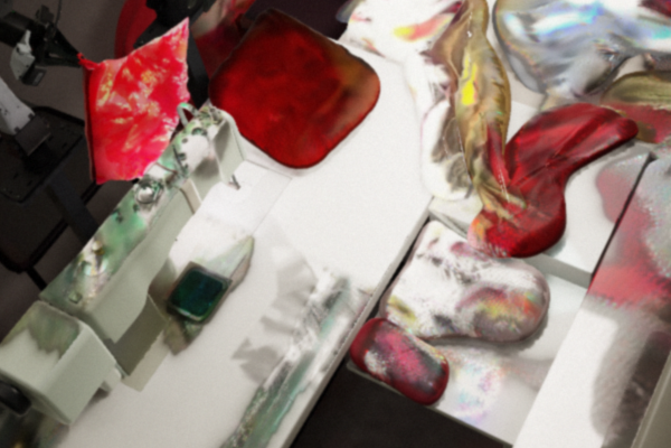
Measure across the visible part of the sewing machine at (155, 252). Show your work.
True span ≈ 59.7 cm
Endpoints: (38, 410), (241, 139)
Span in the image = √((241 − 38)² + (410 − 139)²) = 339 px
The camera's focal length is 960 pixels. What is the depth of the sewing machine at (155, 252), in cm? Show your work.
Depth = focal length × true span / span in the image = 960 × 59.7 / 339 = 169.1 cm
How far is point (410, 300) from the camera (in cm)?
180.4
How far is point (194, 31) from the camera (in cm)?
292.2
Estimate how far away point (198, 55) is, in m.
2.35
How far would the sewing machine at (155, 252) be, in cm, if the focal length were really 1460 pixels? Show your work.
Depth = focal length × true span / span in the image = 1460 × 59.7 / 339 = 257.1 cm
